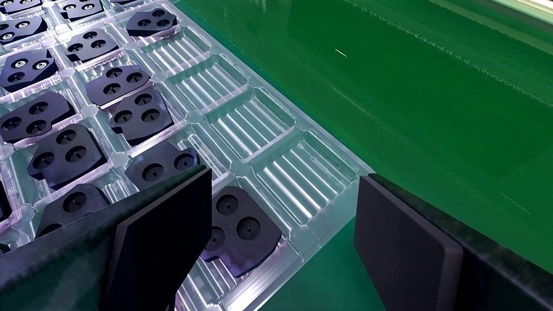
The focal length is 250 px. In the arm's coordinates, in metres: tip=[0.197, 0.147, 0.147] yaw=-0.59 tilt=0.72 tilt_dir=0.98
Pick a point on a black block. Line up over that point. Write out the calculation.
Black block: pixel (147, 28)
Where the gripper would land: (282, 240)
Offset right in the picture: about -0.144 m
Offset up in the picture: about 0.194 m
Picture right, in the arm's axes = (cos(yaw), sin(yaw)) = (cos(-0.59), sin(-0.59)) = (0.831, -0.556)
Picture up, in the arm's axes = (-sin(yaw), cos(yaw)) = (0.556, 0.831)
Move = offset right * picture right + offset up * picture up = -0.144 * (0.831, -0.556) + 0.194 * (0.556, 0.831) = (-0.012, 0.241) m
Target = tip + move = (0.197, 0.147) + (-0.012, 0.241) = (0.185, 0.388) m
Distance to move = sqrt((-0.012)^2 + 0.241^2) = 0.241 m
Lined up to begin with (within 0.02 m)? 0.241 >= 0.02, so no
